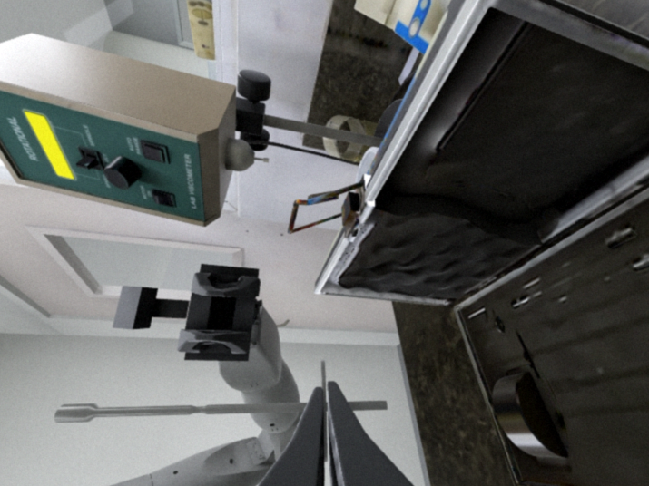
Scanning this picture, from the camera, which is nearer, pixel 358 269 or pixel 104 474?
pixel 358 269

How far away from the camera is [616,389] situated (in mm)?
144

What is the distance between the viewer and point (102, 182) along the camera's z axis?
0.815 feet

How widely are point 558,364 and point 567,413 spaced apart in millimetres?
27

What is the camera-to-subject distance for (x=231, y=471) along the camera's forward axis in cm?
54.8

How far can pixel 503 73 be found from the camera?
115mm

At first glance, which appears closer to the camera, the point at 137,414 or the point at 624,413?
the point at 137,414

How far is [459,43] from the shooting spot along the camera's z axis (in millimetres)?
82

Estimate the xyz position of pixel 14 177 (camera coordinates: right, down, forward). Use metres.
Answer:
(-0.293, -0.063, 0.249)

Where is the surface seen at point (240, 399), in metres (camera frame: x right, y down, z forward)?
(-0.512, 0.958, 1.652)

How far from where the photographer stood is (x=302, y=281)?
126.6 cm

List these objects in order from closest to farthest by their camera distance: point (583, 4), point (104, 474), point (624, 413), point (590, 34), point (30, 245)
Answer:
point (590, 34) < point (624, 413) < point (583, 4) < point (30, 245) < point (104, 474)

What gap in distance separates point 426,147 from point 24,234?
133.0cm

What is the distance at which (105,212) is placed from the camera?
2.791 ft

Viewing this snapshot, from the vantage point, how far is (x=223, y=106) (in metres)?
0.249

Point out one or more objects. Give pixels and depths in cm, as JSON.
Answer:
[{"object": "disc spindle", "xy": [82, 414], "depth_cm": 10.3}, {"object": "short silver cylinder", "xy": [527, 417], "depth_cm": 16.8}]

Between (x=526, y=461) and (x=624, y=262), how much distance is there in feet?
0.472

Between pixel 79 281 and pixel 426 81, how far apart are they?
1.540 metres
